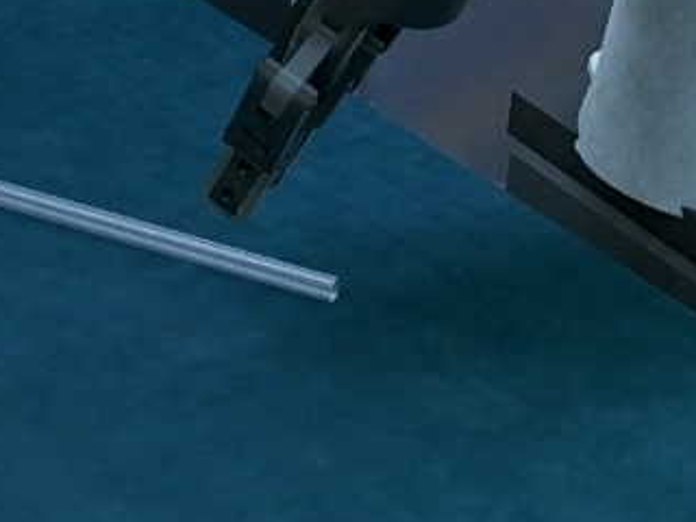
From the viewpoint of this photo, the straw at pixel 18,203 is 137 centimeters away.
For the point at 444,88 versus the point at 692,377, the deeper object is the point at 444,88.
The vector from the point at 692,377 to the straw at pixel 18,203 has a length of 30 centimeters.
Relative to the camera, the point at 364,286 sits at a depth of 135 centimeters.
In camera coordinates, the point at 531,190 has a depth of 147 centimeters.
The depth of the point at 338,414 is 127 centimeters.
